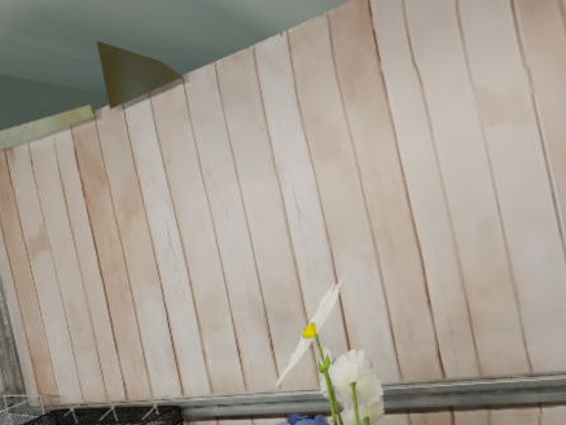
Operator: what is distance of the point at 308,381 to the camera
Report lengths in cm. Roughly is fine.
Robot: around 87 centimeters
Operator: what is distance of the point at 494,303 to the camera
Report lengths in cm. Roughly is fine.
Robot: around 72 centimeters
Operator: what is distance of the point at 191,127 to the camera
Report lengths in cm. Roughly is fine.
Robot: around 96 centimeters
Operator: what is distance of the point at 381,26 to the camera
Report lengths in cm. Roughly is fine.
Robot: around 78 centimeters
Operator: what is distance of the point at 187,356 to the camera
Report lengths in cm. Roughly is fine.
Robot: around 98 centimeters
